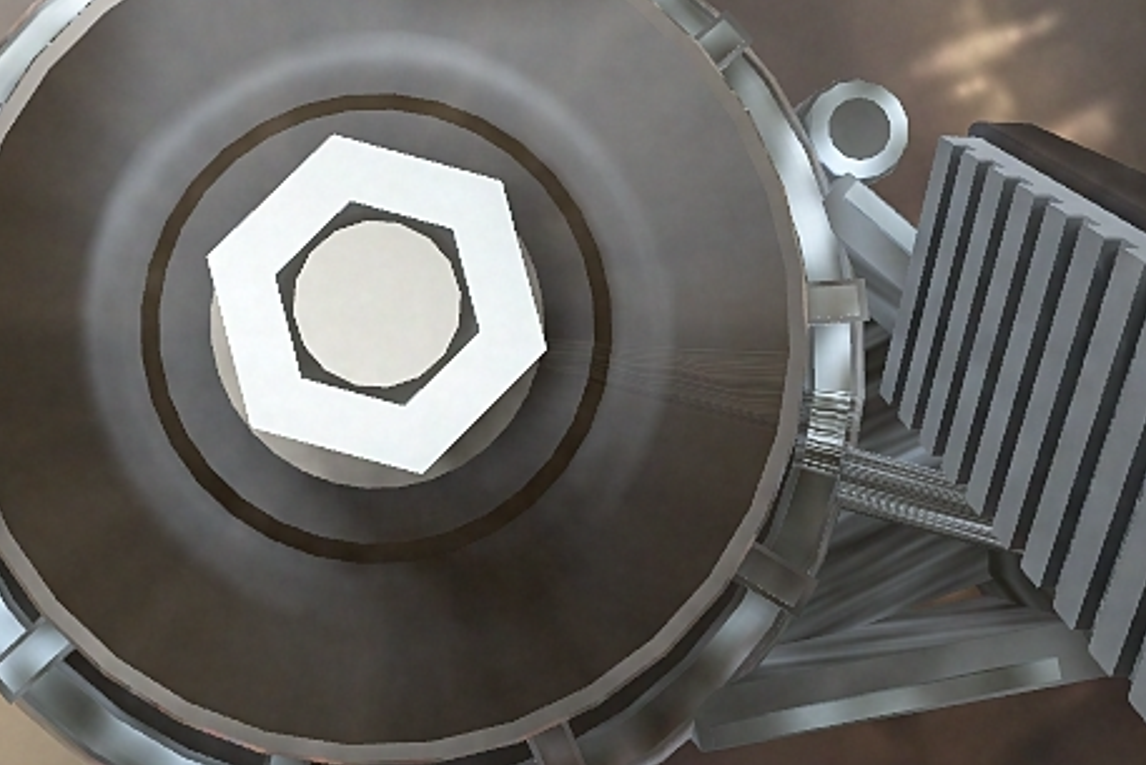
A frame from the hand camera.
Q: Looking at the silver nut, how wide is it (cm)? Number only.
A: 2.5
Q: For this image, determine the depth of the silver nut. In cm, please. Number only.
A: 8.4
